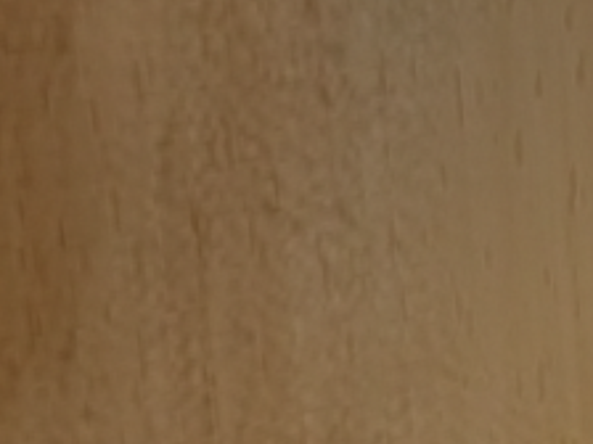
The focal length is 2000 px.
<question>Pixel (424, 336): more than 400 mm from the lens or not? Yes or no?</question>
<answer>No.</answer>
<question>Distance of pixel (364, 299) from the lens? Use mm.</question>
<answer>231 mm.</answer>
<question>distance from pixel (17, 25) to pixel (424, 336)? Use mm.</question>
<answer>62 mm.</answer>
